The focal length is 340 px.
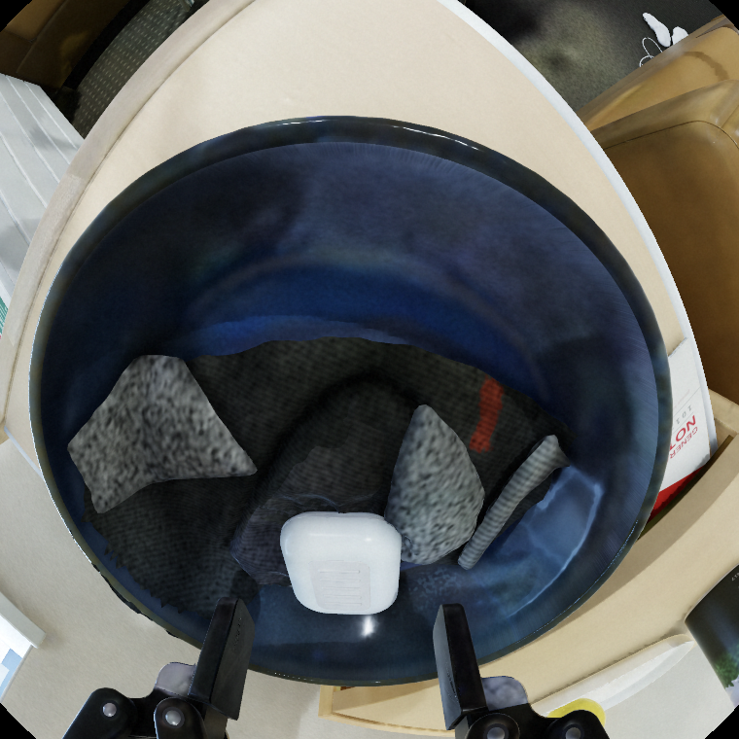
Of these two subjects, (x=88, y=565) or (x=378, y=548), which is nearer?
(x=378, y=548)

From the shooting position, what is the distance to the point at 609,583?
0.450ft

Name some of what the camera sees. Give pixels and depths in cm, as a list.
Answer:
- white plate (600, 683): 16.2 cm

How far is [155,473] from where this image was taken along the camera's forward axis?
0.339 feet

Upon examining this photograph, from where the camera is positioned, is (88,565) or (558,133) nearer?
(558,133)

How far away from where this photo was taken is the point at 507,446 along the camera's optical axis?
0.10 metres

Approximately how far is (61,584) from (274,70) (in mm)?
394

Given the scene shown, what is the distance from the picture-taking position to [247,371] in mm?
98

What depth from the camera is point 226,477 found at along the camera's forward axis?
0.357 ft

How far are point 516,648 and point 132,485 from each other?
0.509 ft

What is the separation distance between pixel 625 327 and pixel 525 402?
4.7 cm

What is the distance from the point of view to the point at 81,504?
0.08m

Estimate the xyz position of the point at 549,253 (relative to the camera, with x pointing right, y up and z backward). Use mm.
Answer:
(39, 25, -64)

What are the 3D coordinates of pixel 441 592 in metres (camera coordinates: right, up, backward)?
(0.032, -0.097, -0.126)

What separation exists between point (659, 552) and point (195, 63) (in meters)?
0.32

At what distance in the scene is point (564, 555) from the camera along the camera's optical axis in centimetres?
9.9

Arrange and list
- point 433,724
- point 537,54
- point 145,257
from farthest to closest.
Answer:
point 537,54
point 433,724
point 145,257

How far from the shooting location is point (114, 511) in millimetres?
93
